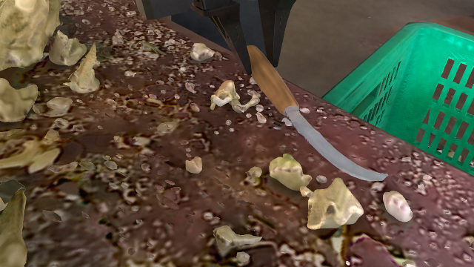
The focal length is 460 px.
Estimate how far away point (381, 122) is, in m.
0.670
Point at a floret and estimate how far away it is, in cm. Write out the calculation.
Location: (327, 211)
Opposite edges: (308, 222), (353, 195)
Apparent size = sqrt((353 - 308)^2 + (222 - 195)^2) = 52 px
Physical size: about 3.6 cm
Distance from the camera = focal length * physical size / apparent size = 460 * 3.6 / 52 = 31.8 cm
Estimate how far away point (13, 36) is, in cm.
39.4
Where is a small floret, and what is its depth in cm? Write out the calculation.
Location: (293, 176)
Opposite edges: (271, 161), (308, 184)
Apparent size = sqrt((308 - 271)^2 + (184 - 161)^2) = 44 px
Physical size: about 3.2 cm
Distance from the camera = focal length * physical size / apparent size = 460 * 3.2 / 44 = 33.5 cm
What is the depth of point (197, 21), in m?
0.622
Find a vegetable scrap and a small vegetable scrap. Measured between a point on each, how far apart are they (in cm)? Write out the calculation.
Vegetable scrap: at (64, 50), depth: about 44.6 cm
Small vegetable scrap: at (393, 204), depth: about 32.0 cm
Difference in the image plane: about 30.8 cm
Depth difference = 44.6 - 32.0 = 12.6 cm
Straight-line distance = sqrt(difference in the image plane^2 + depth difference^2) = sqrt(30.8^2 + 12.6^2) = 33.3 cm
